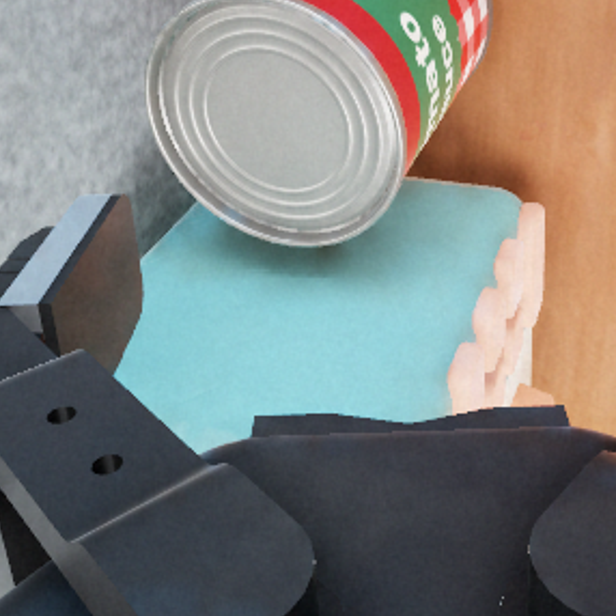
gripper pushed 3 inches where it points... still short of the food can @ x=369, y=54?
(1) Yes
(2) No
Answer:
(2) No
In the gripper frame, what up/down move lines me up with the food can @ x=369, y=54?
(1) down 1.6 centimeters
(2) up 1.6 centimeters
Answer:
(2) up 1.6 centimeters
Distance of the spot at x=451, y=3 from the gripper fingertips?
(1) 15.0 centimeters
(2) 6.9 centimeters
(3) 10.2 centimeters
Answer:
(3) 10.2 centimeters
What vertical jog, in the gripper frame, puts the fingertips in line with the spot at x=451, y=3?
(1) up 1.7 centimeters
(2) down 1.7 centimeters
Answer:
(1) up 1.7 centimeters
